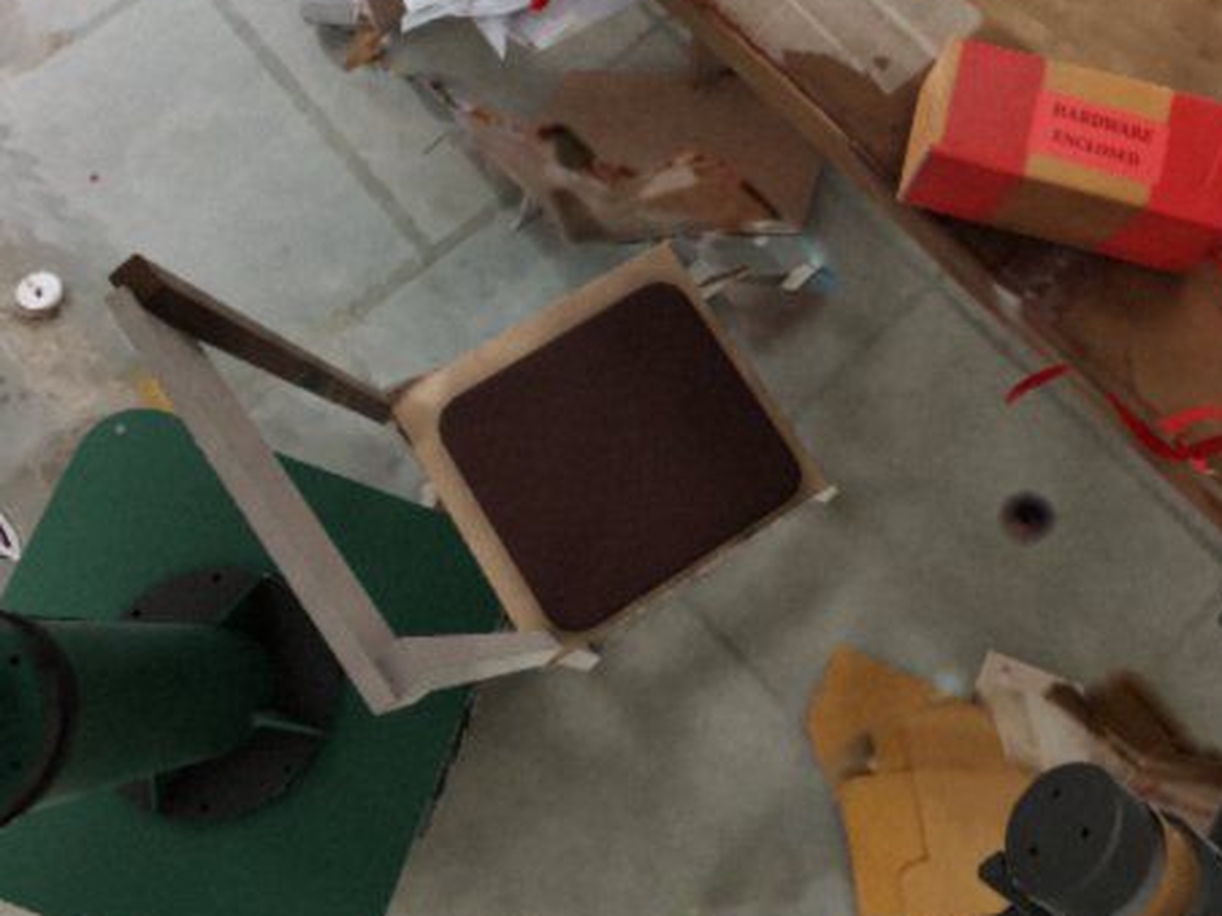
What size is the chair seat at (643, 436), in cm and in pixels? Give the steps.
Real size ≈ 25.9 cm
Edge pixels: (496, 530), (742, 374)
Size in pixels = √((742 − 496)² + (530 − 374)²) = 291 px
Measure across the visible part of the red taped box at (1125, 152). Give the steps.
Real size ≈ 10.2 cm
Edge pixels: (1091, 251), (1149, 84)
Size in pixels = √((1149 − 1091)² + (251 − 84)²) = 177 px
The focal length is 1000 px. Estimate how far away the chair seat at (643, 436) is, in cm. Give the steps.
Depth = focal length × real size / size in pixels = 1000 × 25.9 / 291 = 89.0 cm
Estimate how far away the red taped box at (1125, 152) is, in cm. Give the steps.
Depth = focal length × real size / size in pixels = 1000 × 10.2 / 177 = 57.6 cm
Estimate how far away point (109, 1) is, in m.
1.51
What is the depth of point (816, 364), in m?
1.41
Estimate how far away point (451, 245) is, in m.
1.43
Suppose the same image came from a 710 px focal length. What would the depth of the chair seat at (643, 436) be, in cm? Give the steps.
Depth = focal length × real size / size in pixels = 710 × 25.9 / 291 = 63.2 cm
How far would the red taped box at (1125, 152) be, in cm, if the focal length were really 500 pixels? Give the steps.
Depth = focal length × real size / size in pixels = 500 × 10.2 / 177 = 28.8 cm
